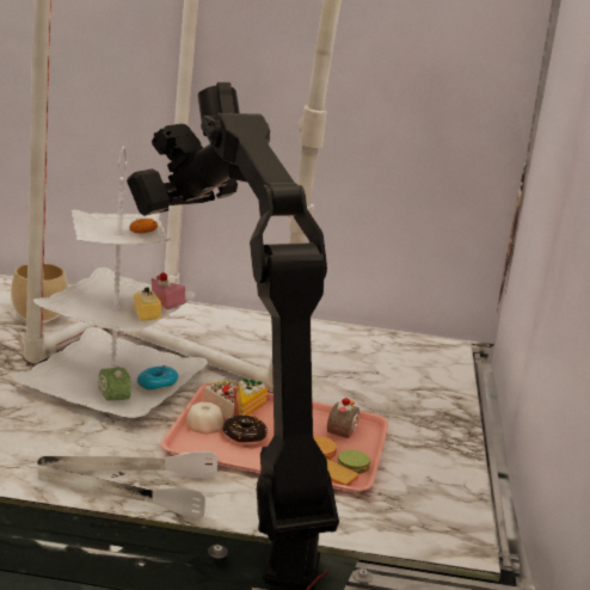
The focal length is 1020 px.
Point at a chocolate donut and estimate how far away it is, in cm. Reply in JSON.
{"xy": [253, 431], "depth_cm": 151.0}
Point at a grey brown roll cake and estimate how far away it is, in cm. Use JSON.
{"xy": [345, 425], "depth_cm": 154.6}
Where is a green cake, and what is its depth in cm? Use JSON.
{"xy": [120, 385], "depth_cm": 157.3}
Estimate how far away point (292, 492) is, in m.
1.198
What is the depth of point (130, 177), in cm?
144.9
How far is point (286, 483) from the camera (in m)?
1.196
